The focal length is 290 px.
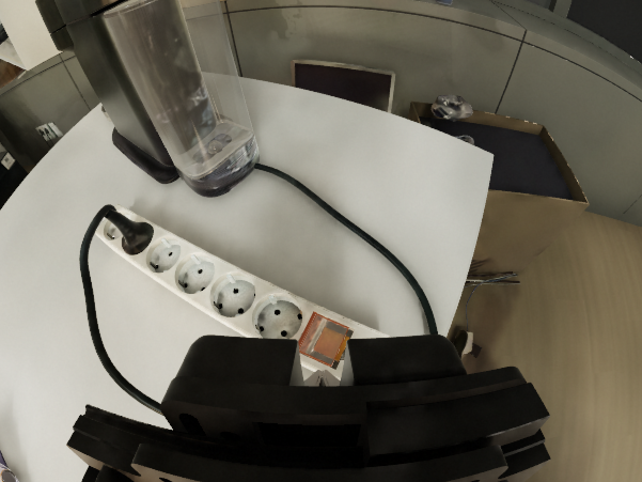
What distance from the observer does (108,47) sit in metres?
0.186

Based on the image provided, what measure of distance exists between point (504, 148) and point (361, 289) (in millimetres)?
863

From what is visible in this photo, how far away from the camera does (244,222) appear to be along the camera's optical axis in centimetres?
30.8

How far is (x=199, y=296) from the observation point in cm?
22.3

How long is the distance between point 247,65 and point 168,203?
85.8 centimetres

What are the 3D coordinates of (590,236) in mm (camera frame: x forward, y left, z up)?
(1115, -1467, 17)

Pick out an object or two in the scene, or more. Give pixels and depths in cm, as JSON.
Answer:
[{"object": "clear water tank", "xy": [173, 80], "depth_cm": 19.7}, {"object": "black power cable", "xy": [95, 335], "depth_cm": 14.6}]

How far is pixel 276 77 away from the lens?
3.172 ft

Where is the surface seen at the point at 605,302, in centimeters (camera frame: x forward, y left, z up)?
(92.9, -139.7, -30.8)

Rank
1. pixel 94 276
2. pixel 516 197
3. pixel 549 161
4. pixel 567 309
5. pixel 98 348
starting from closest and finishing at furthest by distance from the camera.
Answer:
pixel 98 348 < pixel 94 276 < pixel 516 197 < pixel 549 161 < pixel 567 309

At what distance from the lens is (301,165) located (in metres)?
0.348

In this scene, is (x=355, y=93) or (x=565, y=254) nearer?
(x=355, y=93)

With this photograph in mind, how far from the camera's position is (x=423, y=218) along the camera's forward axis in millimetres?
304

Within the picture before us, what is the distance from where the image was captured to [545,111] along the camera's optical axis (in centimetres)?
82.8

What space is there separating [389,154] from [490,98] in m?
0.855

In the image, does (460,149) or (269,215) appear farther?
(460,149)

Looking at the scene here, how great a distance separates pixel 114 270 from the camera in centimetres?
28.1

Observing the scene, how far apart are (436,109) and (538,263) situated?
0.858m
